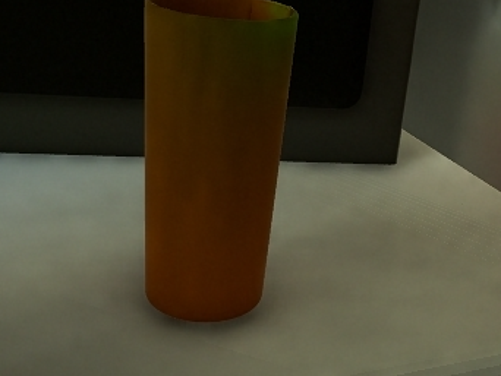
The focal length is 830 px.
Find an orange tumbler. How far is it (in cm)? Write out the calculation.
Pixel: (238, 138)
Endpoints: (145, 157), (279, 157)
Span in pixels = 279 − 145 = 134 px
True span ≈ 5.0 cm
Depth = focal length × true span ÷ span in pixels = 830 × 5.0 ÷ 134 = 31.0 cm
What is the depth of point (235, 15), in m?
0.333
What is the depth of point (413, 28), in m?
0.503
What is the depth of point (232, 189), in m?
0.306
